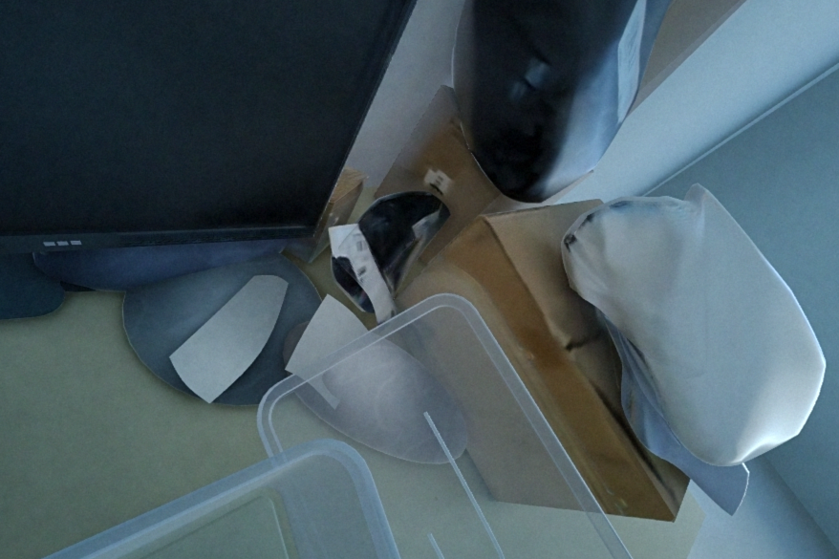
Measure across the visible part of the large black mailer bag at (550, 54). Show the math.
True span ≈ 23.9 cm
Endpoints: (455, 29), (641, 79)
Apparent span = √((641 - 455)² + (79 - 29)²) = 193 px
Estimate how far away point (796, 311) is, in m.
0.258
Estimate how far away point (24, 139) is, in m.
0.197
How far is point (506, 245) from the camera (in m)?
0.315
